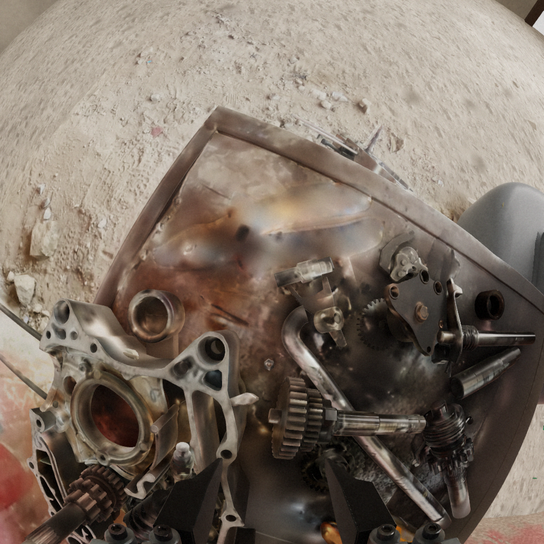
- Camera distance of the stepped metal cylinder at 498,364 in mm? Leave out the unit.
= 198
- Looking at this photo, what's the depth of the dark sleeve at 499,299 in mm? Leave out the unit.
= 217
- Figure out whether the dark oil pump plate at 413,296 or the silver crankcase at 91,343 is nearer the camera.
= silver crankcase
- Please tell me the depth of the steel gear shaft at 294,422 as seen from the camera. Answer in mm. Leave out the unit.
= 160
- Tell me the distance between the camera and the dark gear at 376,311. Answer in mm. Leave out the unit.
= 219
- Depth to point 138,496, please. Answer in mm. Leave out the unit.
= 140
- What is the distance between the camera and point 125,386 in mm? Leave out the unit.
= 180
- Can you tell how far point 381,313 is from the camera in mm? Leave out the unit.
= 219
